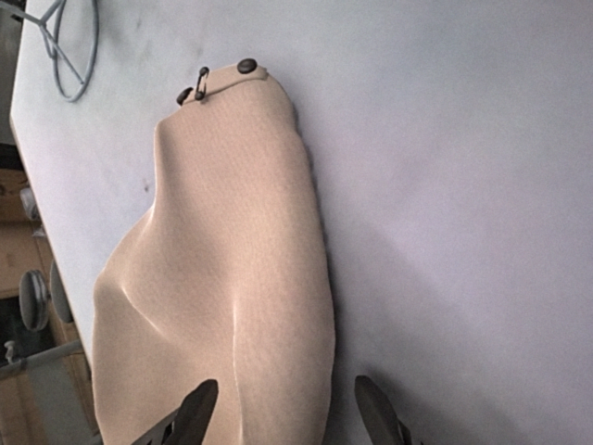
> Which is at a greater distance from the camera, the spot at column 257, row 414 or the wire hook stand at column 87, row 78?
That would be the wire hook stand at column 87, row 78.
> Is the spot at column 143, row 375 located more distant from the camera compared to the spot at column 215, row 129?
Yes.
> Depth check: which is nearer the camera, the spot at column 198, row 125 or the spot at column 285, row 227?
It looks like the spot at column 285, row 227 is nearer.
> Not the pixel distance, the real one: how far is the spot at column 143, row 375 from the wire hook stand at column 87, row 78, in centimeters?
I get 31.2 cm.
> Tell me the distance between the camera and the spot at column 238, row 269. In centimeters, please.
Roughly 13.1 cm.
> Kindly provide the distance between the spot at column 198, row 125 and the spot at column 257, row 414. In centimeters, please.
Estimated: 13.7 cm.
